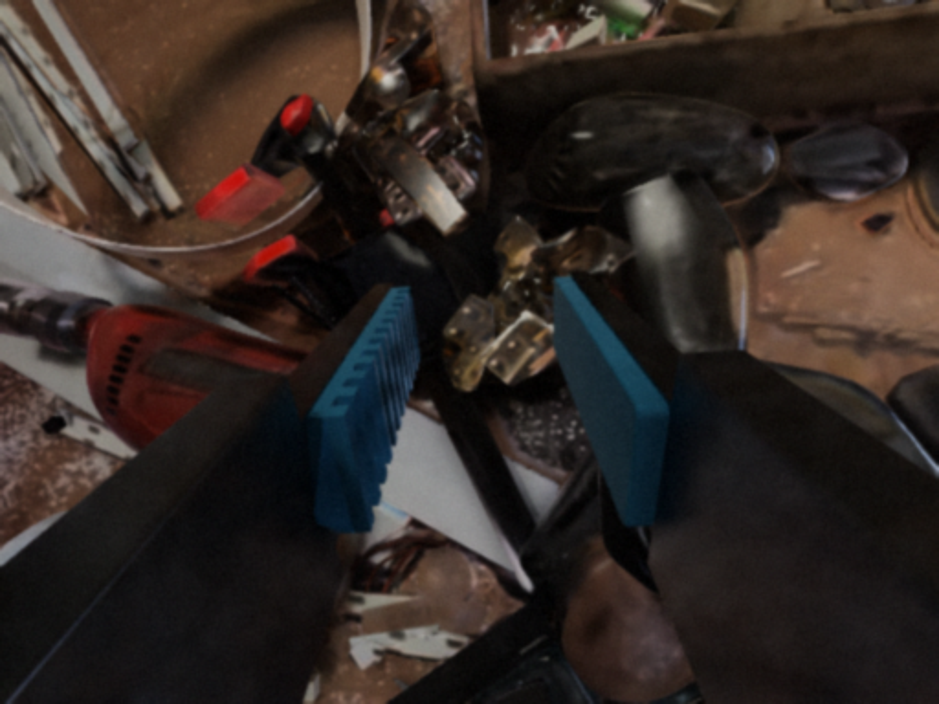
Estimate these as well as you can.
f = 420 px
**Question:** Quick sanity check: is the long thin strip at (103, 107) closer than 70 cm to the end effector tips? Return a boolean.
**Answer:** True

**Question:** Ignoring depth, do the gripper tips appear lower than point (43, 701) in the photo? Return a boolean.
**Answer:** False

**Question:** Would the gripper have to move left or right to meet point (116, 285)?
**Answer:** left

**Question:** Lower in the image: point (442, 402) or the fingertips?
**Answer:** Point (442, 402)

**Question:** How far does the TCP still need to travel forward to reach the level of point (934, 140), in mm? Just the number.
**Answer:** 189

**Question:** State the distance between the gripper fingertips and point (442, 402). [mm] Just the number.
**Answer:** 169

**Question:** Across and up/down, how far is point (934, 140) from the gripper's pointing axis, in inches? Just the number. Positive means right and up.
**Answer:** (+10.1, +1.5)

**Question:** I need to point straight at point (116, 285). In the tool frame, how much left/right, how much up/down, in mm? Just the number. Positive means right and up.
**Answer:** (-253, -51)

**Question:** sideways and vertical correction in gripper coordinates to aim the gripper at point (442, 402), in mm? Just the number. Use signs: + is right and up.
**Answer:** (-21, -102)

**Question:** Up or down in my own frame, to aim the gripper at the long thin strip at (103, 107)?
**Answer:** up

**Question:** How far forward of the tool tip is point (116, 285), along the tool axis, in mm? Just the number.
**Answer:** 200

